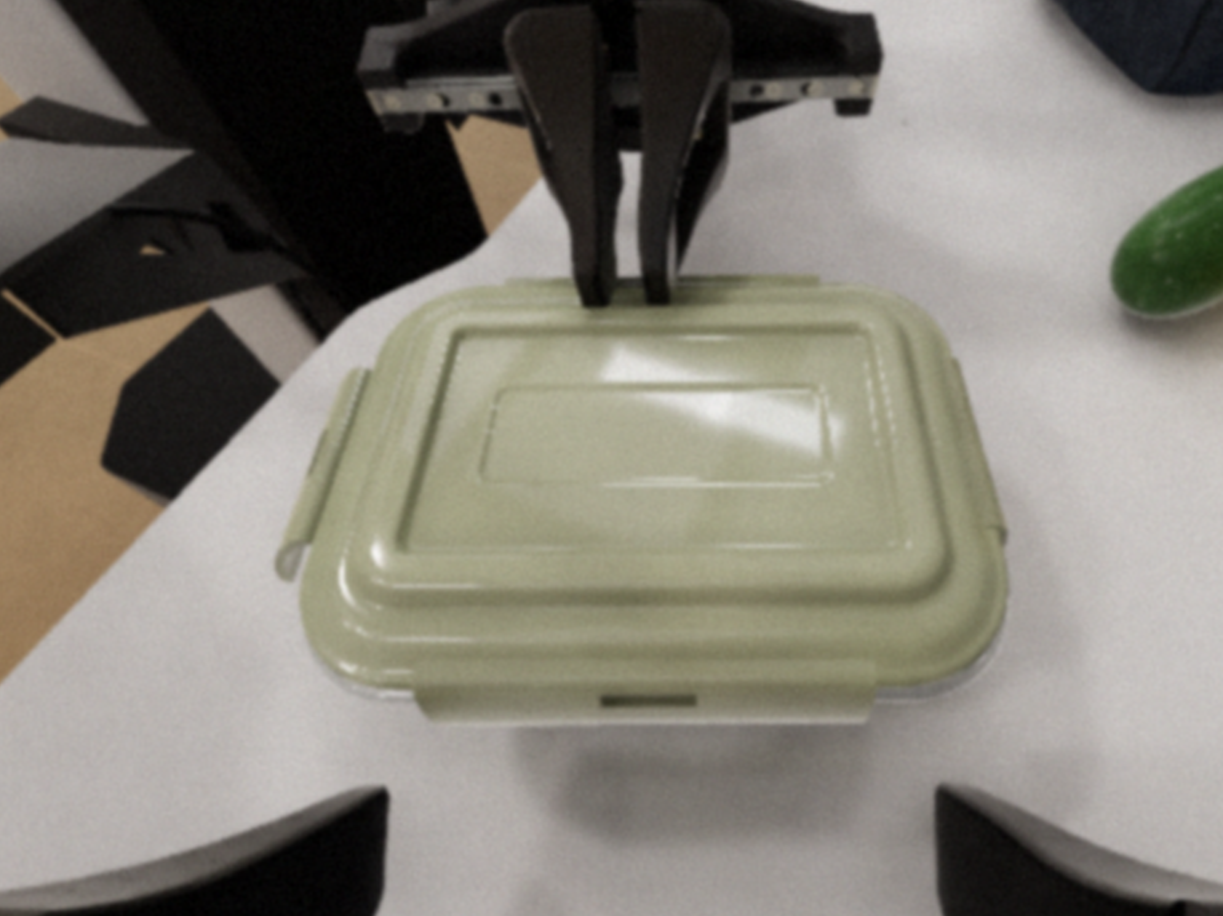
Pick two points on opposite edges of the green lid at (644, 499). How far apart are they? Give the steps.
True size ≈ 14.8 cm
Endpoints: (293, 502), (998, 496)
Apparent size = √((998 - 293)² + (502 - 496)²) = 705 px
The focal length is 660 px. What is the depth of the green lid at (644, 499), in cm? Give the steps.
Depth = focal length · true size / apparent size = 660 · 14.8 / 705 = 13.9 cm
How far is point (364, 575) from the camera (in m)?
0.123
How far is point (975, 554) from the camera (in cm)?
12.8
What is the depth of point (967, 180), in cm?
28.0
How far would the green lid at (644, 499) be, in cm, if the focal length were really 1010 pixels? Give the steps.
Depth = focal length · true size / apparent size = 1010 · 14.8 / 705 = 21.2 cm
